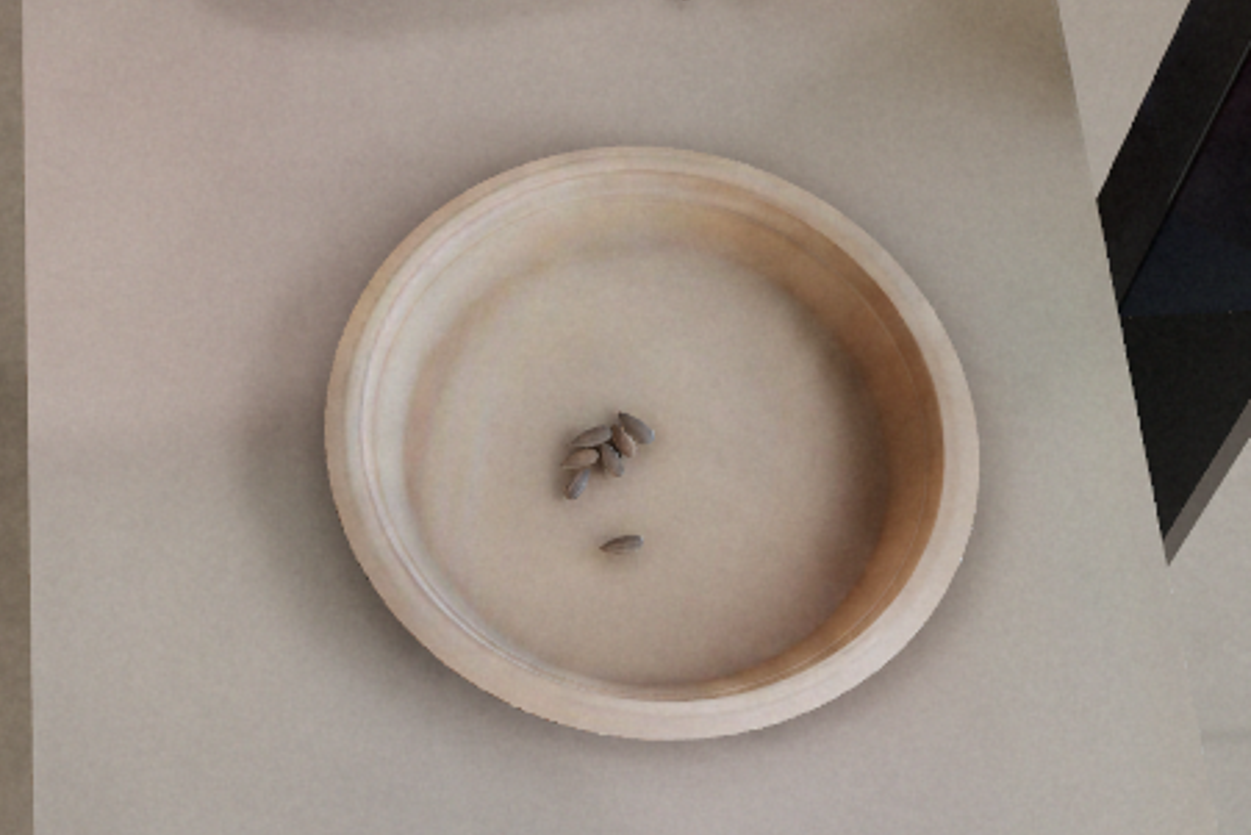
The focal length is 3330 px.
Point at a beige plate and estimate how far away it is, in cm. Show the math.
Position in the image: (816, 450)
Endpoints: (424, 219), (876, 671)
Span in pixels = √((876 − 424)² + (671 − 219)²) = 639 px
Actual span ≈ 22.0 cm
Depth = focal length × actual span / span in pixels = 3330 × 22.0 / 639 = 114.6 cm
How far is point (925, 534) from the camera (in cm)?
111.6
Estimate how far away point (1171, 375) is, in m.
1.372
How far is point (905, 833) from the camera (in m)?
1.087
